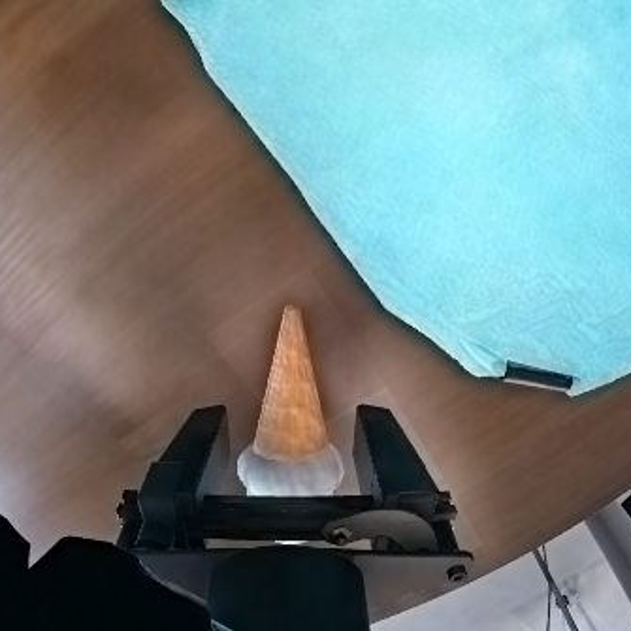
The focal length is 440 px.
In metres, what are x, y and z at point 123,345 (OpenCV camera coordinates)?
(-0.080, 0.011, 0.170)

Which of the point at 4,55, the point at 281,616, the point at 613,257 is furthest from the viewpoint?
the point at 613,257

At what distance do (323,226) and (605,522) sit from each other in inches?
55.08

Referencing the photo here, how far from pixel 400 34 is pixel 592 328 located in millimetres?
147

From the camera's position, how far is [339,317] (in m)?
0.17

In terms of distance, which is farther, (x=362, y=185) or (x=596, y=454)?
(x=596, y=454)

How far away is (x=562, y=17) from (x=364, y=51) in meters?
0.08

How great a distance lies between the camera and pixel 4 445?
0.609 ft

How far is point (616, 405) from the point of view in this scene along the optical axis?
7.62 inches

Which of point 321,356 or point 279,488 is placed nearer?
point 279,488

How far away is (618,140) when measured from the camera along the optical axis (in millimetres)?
144

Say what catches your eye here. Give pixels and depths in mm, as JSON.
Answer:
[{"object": "turquoise cloth", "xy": [601, 10], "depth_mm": 124}]

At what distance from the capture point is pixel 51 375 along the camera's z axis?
173 mm

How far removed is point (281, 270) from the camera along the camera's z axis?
16.3 centimetres

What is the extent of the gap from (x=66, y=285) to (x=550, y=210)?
0.20m

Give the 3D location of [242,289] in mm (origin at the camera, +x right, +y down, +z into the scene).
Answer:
(-28, -10, 165)

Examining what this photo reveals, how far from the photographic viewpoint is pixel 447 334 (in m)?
0.17

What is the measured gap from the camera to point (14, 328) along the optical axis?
0.538 ft
